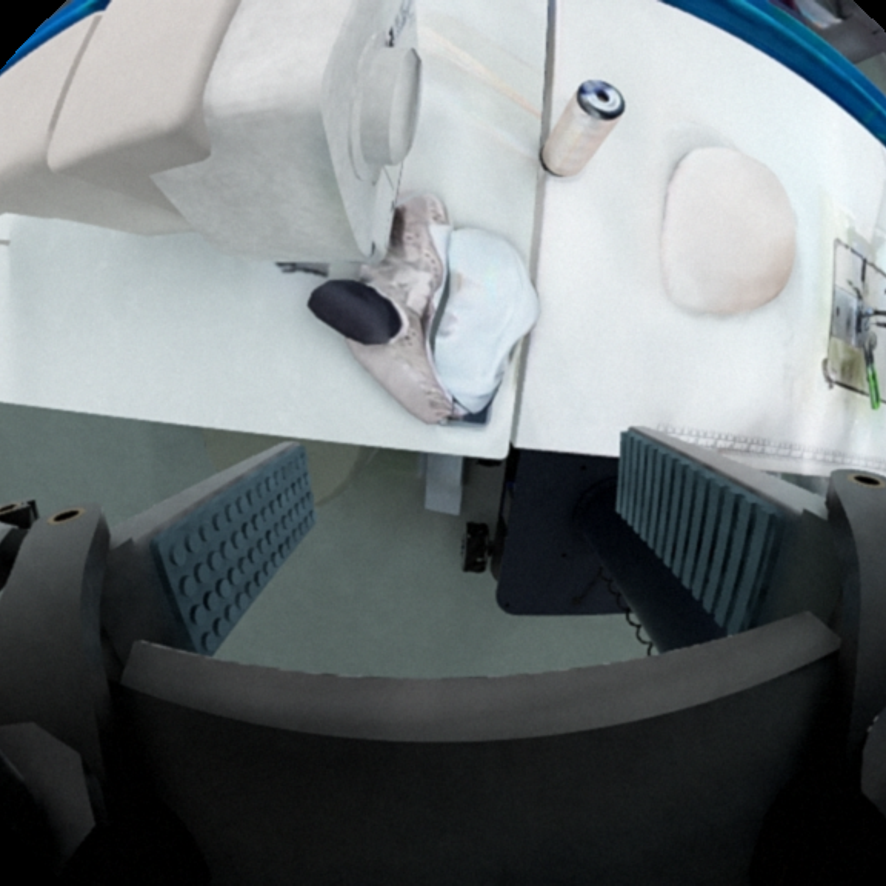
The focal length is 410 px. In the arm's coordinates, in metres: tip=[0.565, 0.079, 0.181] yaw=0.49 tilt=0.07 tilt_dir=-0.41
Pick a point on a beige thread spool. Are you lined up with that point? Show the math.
Beige thread spool: pixel (562, 153)
Where the gripper would land: (450, 381)
Error right in the image: about 0.092 m
Error up in the image: about 0.180 m
Image right, in the arm's axes = (cos(yaw), sin(yaw)) = (cos(0.49), sin(0.49)) = (0.882, 0.471)
Image up, in the arm's axes = (-sin(yaw), cos(yaw)) = (-0.471, 0.882)
Move = error right * image right + error up * image up = 0.092 * (0.882, 0.471) + 0.180 * (-0.471, 0.882) = (-0.004, 0.202) m
Goal = tip + move = (0.565, 0.079) + (-0.004, 0.202) = (0.561, 0.281) m
Length of the move = sqrt((-0.004)^2 + 0.202^2) = 0.202 m
Lined up (within 0.02 m)? 0.202 >= 0.02, so no
